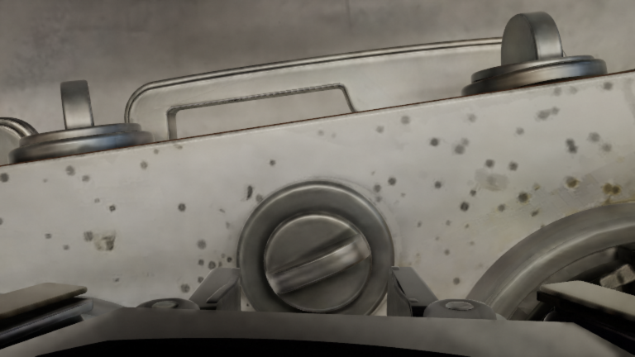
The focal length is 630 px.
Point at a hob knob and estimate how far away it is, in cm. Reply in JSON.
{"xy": [312, 251], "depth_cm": 20.3}
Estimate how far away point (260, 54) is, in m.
0.770
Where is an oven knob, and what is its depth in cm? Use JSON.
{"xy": [537, 33], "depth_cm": 24.3}
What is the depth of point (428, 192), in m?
0.214
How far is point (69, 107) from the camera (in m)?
0.246
